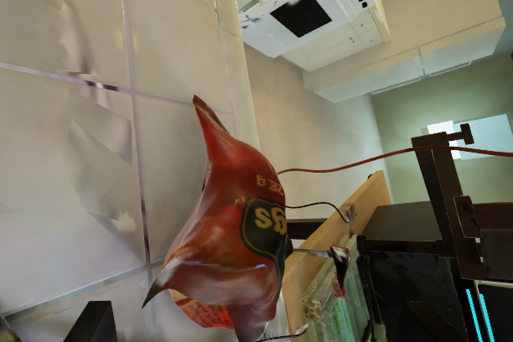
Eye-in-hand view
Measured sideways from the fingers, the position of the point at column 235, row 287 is 4 mm left.
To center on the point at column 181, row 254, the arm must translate left.
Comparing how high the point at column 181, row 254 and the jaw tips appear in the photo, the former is higher.
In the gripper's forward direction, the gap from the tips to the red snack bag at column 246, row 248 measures 21 mm.
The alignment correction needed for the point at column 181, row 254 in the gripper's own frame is 25 mm left and 12 mm up.
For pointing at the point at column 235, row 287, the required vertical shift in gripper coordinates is down.
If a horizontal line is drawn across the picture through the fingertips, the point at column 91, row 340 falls below it.
